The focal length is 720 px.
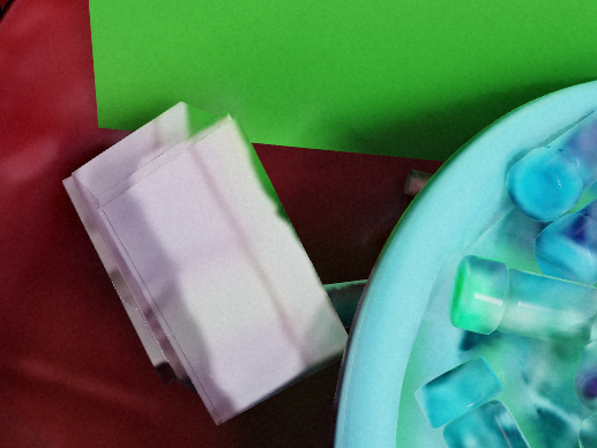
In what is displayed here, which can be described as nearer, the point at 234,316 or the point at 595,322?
the point at 595,322

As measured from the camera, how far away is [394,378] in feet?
0.584

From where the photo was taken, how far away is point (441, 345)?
212 mm

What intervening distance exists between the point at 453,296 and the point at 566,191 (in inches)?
1.83

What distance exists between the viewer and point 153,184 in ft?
0.717

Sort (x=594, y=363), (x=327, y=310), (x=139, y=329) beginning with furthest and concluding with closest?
(x=139, y=329) > (x=327, y=310) > (x=594, y=363)

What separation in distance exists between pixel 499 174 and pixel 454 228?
0.028 metres

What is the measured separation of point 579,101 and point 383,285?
10.5 cm

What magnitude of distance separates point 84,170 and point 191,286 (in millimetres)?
62

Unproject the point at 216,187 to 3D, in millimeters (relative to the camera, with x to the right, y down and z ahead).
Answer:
(-24, -11, 212)

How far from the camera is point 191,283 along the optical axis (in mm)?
217

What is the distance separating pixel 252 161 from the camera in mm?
207

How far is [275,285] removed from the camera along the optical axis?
0.207 m

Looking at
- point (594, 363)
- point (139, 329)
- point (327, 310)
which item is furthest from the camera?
point (139, 329)

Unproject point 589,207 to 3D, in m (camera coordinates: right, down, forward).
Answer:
(0.088, -0.005, 0.213)

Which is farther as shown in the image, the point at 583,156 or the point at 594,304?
the point at 583,156

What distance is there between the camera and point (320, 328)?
0.202 meters

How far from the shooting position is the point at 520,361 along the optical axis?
202 mm

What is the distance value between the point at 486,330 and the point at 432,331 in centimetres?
2.4

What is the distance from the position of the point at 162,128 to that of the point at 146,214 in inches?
1.21

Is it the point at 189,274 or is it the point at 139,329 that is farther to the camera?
the point at 139,329

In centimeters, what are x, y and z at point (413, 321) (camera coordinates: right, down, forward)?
(3.1, 2.6, 19.2)

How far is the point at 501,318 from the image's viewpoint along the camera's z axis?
193mm
